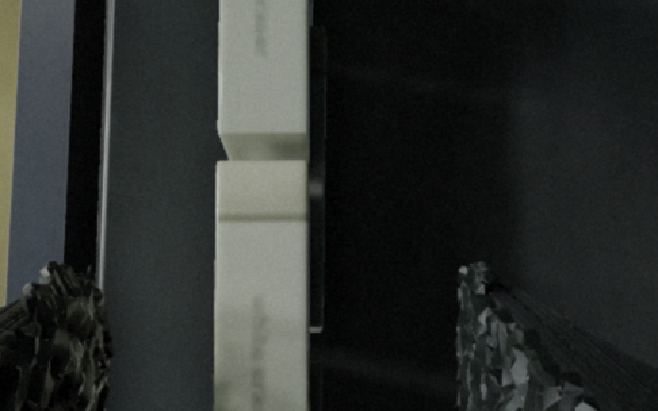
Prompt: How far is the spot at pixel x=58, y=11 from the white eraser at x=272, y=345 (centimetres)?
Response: 8.2cm

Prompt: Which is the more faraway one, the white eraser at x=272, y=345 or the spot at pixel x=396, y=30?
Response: the spot at pixel x=396, y=30

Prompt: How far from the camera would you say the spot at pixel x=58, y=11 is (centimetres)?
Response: 15.5cm

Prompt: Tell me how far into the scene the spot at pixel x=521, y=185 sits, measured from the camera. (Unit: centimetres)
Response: 14.1cm

